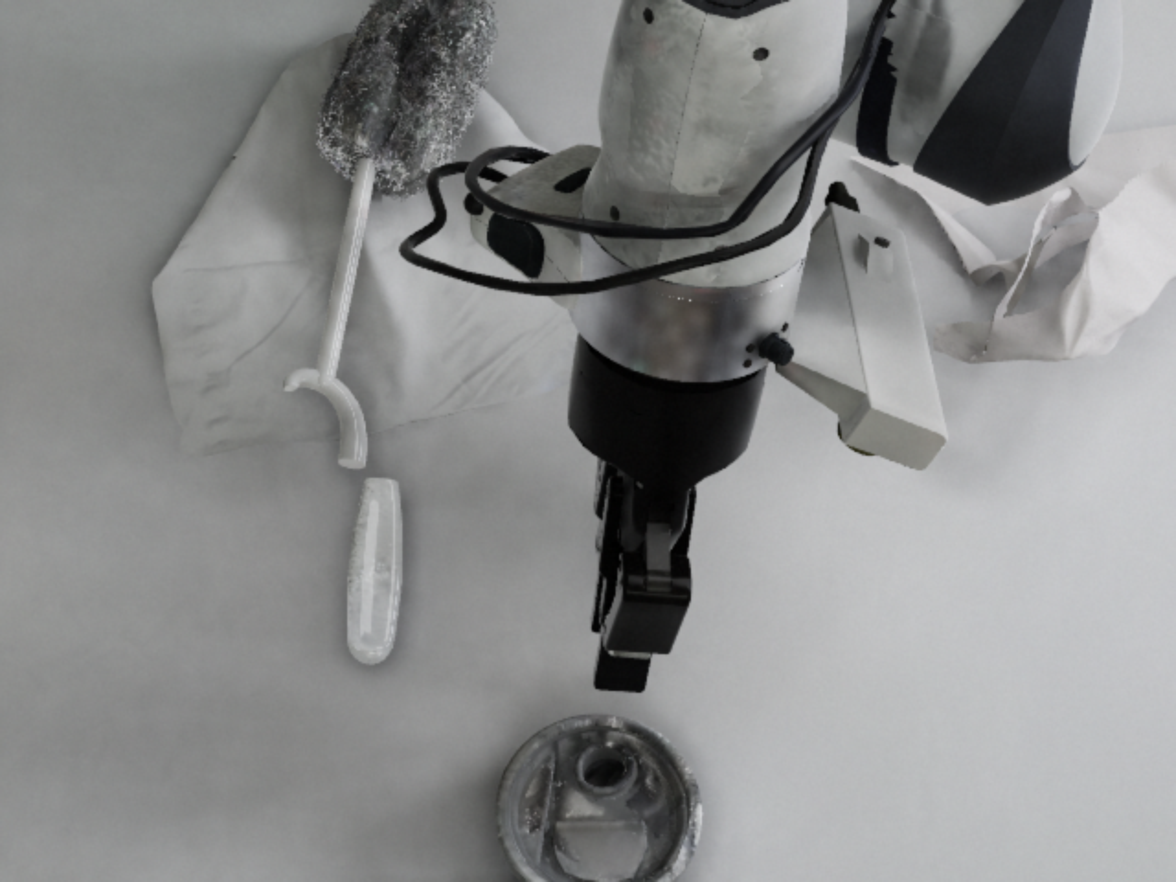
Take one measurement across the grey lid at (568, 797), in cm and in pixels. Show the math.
Actual span ≈ 8.5 cm
Opposite edges: (496, 797), (700, 797)
Apparent span = 700 − 496 = 204 px
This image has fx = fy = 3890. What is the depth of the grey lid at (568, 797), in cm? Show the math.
Depth = focal length × actual span / apparent span = 3890 × 8.5 / 204 = 162.1 cm
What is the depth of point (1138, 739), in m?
1.651
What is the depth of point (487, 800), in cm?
164.5
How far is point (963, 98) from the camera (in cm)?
145.4
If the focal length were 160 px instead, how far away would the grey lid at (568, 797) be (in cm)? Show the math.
Depth = focal length × actual span / apparent span = 160 × 8.5 / 204 = 6.7 cm
